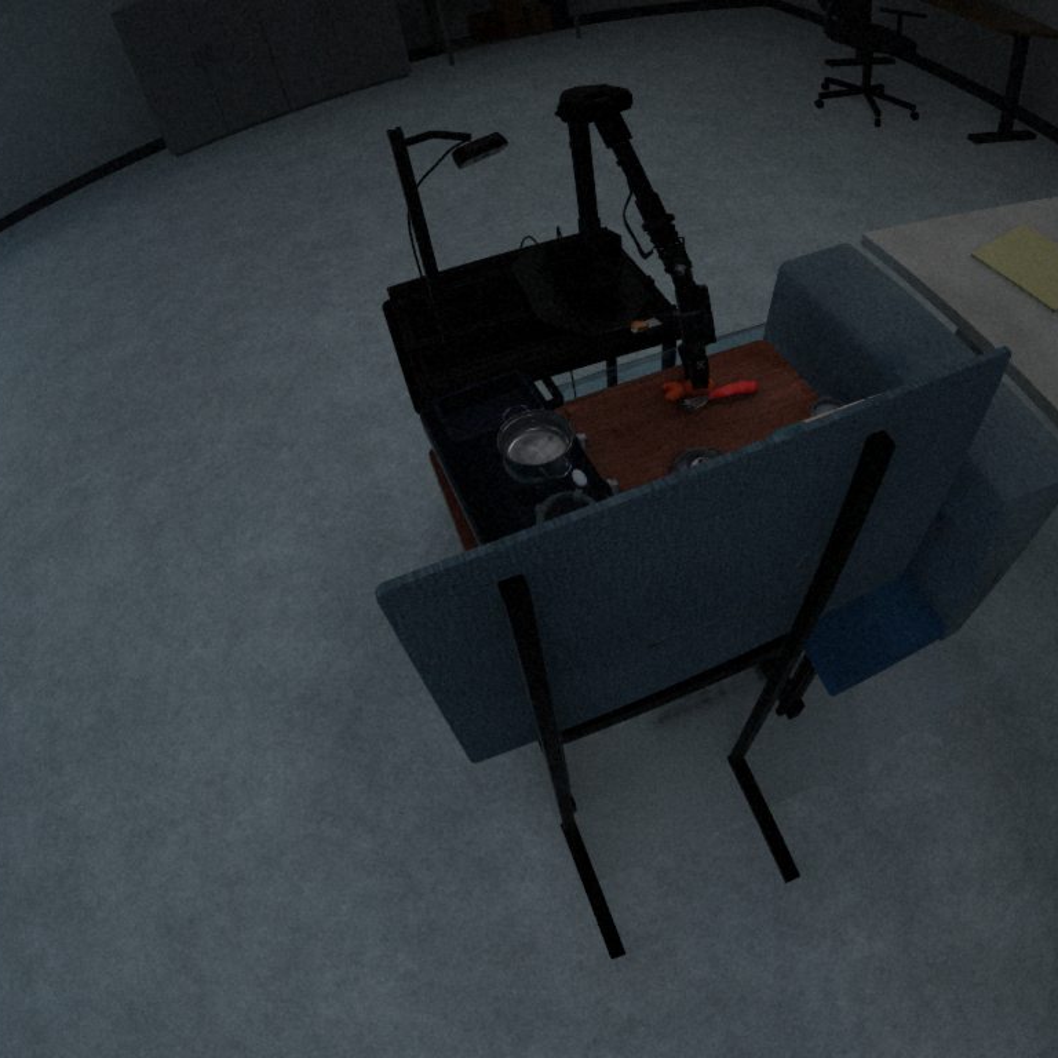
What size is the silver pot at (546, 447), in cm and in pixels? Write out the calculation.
Actual span ≈ 9.9 cm
Opposite edges: (497, 438), (571, 444)
Apparent span = √((571 − 497)² + (444 − 438)²) = 74 px
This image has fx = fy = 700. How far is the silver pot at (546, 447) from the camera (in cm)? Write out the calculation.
Depth = focal length × actual span ÷ apparent span = 700 × 9.9 ÷ 74 = 93.6 cm
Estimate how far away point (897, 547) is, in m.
0.80
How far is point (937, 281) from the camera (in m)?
1.03
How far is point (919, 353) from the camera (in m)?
0.86
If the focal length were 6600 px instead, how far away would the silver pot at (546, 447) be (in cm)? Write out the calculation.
Depth = focal length × actual span ÷ apparent span = 6600 × 9.9 ÷ 74 = 883.0 cm
